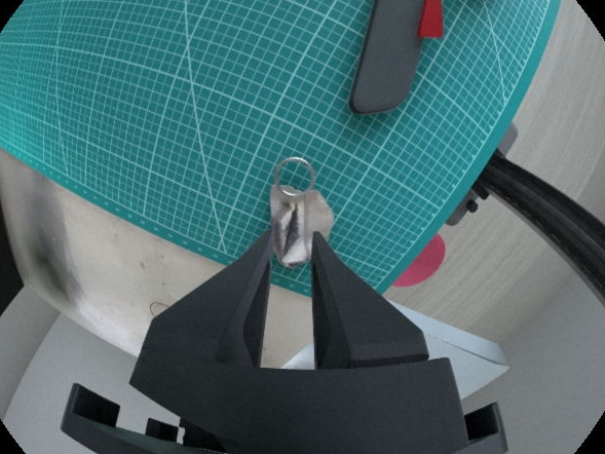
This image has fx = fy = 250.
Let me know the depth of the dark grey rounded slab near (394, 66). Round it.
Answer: I'd estimate 8 cm.
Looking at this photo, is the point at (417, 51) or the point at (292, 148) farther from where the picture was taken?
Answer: The point at (292, 148) is deeper.
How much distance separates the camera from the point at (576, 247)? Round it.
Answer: 24 cm or so.
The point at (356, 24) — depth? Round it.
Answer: I'd say 8 cm.
